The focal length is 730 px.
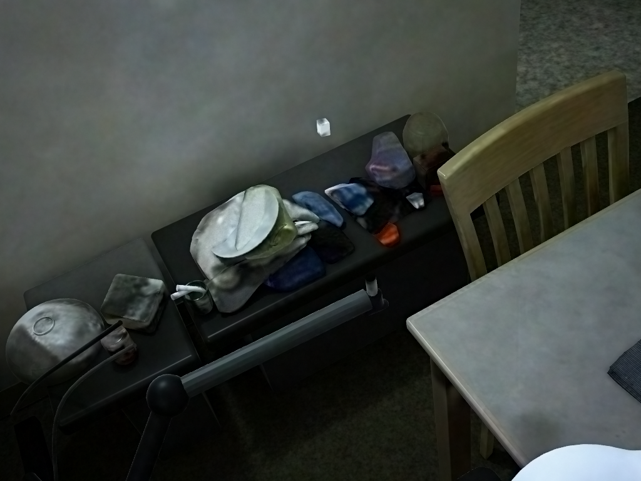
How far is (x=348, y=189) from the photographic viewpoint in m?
1.82

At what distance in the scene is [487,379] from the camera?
1.11 meters

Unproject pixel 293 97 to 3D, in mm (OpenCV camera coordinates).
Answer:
(-71, -370, 1880)

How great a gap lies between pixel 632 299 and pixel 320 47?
1.01 m

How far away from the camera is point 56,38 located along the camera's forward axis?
1.50 m

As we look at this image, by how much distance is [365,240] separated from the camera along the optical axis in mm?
1758

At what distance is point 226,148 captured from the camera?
188.4 cm

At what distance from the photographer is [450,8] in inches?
76.22

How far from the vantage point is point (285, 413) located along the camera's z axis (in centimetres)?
198.3

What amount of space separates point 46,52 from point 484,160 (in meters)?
0.93

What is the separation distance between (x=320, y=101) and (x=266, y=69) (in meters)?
0.20

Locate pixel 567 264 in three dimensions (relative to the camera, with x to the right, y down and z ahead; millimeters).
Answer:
(421, 41, 1237)

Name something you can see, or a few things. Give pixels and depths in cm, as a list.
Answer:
- chair (577, 106): 132.3 cm
- grey cloth (226, 296): 164.1 cm
- grey block (127, 300): 168.1 cm
- purple cloth (388, 162): 182.5 cm
- off-white cloth (226, 220): 169.9 cm
- dark blue cloth (310, 262): 168.9 cm

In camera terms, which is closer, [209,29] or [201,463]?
[209,29]

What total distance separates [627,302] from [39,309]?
125.7 centimetres

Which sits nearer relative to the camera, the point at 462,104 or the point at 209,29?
the point at 209,29

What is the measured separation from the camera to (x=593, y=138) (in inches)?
54.41

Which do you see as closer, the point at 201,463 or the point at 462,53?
the point at 201,463
